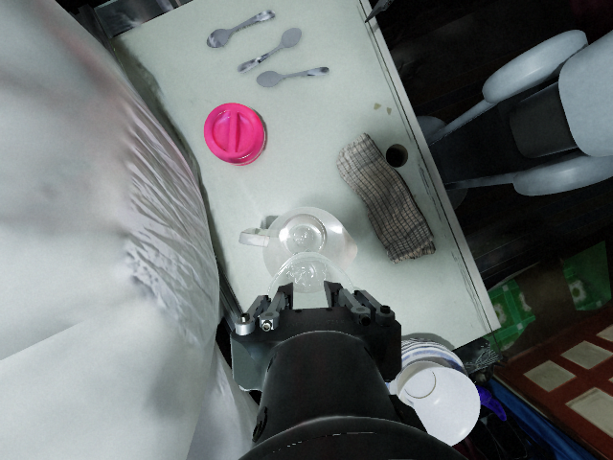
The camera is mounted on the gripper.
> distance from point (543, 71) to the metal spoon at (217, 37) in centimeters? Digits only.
67.4
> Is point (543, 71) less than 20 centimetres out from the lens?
no
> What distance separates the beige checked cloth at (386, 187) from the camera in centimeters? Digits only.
54.1
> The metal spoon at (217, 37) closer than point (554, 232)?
yes
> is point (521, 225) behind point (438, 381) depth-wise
yes
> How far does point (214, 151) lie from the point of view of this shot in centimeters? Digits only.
47.7
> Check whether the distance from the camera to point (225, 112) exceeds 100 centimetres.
no
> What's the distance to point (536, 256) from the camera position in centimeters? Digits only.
138.0
